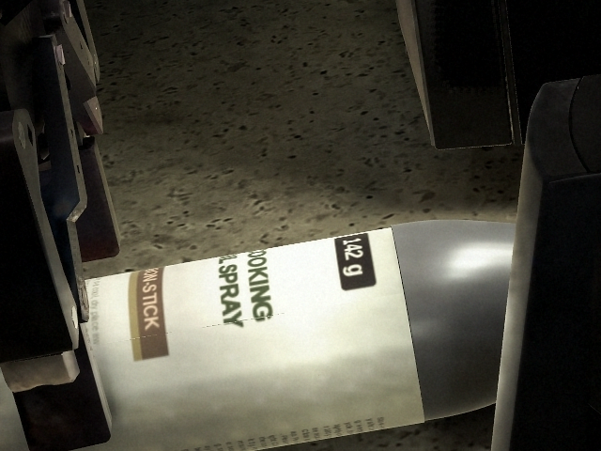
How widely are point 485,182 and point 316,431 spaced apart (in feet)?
0.496

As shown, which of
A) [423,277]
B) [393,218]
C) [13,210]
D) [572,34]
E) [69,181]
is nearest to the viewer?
[13,210]

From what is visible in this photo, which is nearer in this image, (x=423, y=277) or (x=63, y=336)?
(x=63, y=336)

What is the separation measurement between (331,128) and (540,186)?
14.02 inches

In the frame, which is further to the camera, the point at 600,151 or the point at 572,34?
the point at 572,34

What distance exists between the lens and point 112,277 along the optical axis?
1.518ft

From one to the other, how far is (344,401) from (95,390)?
0.067m

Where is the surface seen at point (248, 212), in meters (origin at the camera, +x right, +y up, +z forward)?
(-0.018, 0.004, 0.584)

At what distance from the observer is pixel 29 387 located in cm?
40.4

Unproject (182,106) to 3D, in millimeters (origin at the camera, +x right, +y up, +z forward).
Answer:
(-45, 46, 660)

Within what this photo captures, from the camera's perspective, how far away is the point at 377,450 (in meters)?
0.465

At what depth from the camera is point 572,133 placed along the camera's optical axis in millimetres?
279

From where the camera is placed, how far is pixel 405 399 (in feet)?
1.463

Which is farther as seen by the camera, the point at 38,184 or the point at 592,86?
the point at 38,184

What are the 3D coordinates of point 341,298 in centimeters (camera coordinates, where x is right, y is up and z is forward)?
(1.1, -1.9, 44.2)

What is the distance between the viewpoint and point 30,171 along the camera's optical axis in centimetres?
36.4

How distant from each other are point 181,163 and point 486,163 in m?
0.112

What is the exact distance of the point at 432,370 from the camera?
1.449 feet

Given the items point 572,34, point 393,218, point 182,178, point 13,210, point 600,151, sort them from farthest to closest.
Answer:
point 182,178, point 393,218, point 572,34, point 13,210, point 600,151

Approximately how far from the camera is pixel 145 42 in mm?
716

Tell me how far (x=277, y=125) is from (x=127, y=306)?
0.198 m

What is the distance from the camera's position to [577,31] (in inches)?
20.36

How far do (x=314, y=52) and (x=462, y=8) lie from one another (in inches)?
6.65
